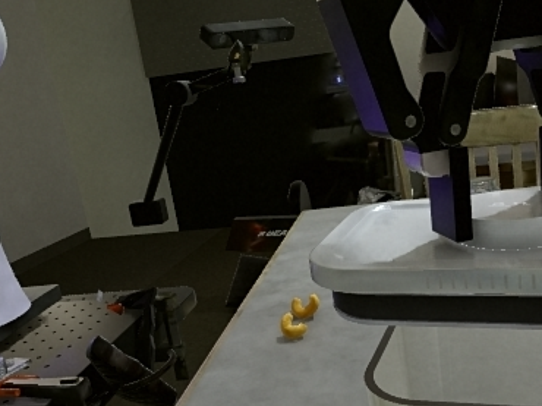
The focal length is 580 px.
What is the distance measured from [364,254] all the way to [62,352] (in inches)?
22.77

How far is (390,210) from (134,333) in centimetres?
55.7

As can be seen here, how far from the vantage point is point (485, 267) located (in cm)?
19.4

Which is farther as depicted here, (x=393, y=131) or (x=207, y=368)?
(x=207, y=368)

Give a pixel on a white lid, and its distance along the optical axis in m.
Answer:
(393, 280), 0.208 m

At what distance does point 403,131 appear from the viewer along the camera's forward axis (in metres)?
0.20

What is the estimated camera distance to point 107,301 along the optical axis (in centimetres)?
87.9

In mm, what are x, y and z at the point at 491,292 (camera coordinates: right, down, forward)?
(77, 31, 194)

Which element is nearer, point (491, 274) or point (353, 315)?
point (491, 274)

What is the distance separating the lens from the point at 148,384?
68.4 centimetres

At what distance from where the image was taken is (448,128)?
208mm

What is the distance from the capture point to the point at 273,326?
693 mm

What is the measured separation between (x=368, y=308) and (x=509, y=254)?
5.7 cm

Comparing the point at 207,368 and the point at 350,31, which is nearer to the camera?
the point at 350,31

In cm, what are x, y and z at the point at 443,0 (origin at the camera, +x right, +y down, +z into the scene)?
(6.1, -7.1, 20.3)

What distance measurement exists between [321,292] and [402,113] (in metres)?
0.60

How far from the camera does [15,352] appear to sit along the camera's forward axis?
2.425 feet

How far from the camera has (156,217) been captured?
145.1cm
